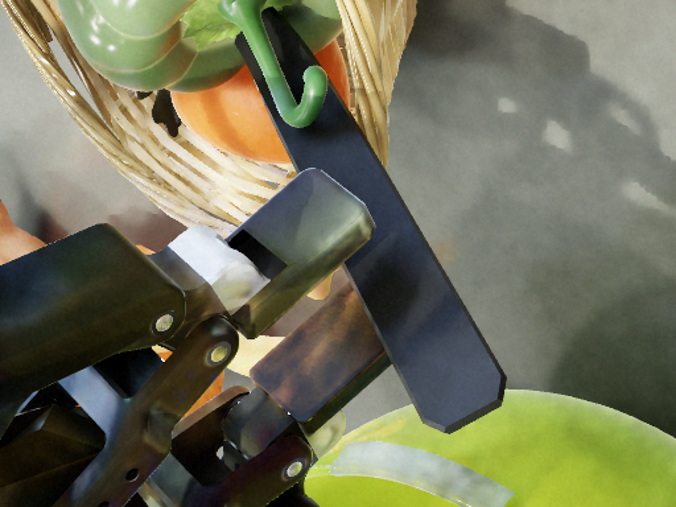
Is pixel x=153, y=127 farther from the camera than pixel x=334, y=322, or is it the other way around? pixel x=153, y=127
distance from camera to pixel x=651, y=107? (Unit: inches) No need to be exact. 19in
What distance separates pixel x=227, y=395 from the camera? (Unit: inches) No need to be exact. 17in
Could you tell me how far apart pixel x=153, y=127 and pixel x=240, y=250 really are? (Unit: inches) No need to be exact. 6in
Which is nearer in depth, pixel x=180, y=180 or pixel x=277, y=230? pixel x=277, y=230
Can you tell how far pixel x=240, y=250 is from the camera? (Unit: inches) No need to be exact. 17in
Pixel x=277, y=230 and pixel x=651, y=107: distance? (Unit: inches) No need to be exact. 5in
